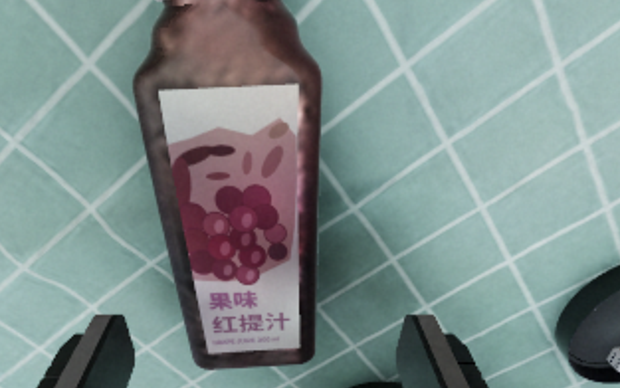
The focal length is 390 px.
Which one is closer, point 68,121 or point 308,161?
point 308,161

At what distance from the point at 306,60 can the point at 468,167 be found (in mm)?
97

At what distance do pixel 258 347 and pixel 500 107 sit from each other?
14.3 cm

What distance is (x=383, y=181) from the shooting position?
18.4cm

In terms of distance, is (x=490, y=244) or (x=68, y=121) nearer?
(x=68, y=121)

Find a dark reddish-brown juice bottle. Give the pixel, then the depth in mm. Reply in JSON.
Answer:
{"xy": [236, 240], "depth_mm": 143}

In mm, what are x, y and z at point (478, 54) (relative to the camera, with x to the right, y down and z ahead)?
(62, -49, 169)

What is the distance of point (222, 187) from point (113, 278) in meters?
0.098

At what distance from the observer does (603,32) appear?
17.3 centimetres

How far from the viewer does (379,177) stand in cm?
18.3

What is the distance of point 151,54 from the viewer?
12.4cm

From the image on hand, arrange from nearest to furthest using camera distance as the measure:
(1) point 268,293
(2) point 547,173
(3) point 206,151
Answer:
(3) point 206,151, (1) point 268,293, (2) point 547,173

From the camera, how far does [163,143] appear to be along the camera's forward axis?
127 mm

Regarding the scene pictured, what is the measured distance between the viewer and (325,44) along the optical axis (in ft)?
0.530

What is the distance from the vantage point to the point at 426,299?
21.3 centimetres

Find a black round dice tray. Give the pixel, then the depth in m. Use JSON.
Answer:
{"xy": [585, 345], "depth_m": 0.232}

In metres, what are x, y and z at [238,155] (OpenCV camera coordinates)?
(-0.025, -0.011, 0.131)

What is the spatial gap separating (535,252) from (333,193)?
4.45 inches

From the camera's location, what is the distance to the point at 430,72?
0.170 m
